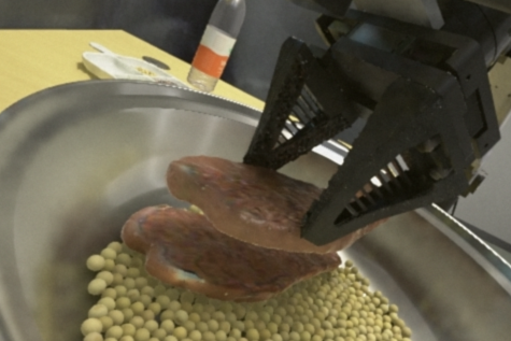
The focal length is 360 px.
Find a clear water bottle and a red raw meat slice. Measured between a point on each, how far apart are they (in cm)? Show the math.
Clear water bottle: at (210, 73), depth ~ 74.1 cm
Red raw meat slice: at (230, 187), depth ~ 17.0 cm
Offset across the image ~ 27.2 cm
Depth offset = 74.1 - 17.0 = 57.1 cm
Distance = sqrt(offset across the image**2 + depth offset**2) = sqrt(27.2**2 + 57.1**2) = 63.2 cm
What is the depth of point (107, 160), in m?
0.184
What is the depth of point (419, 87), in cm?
13.1
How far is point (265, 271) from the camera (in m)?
0.202
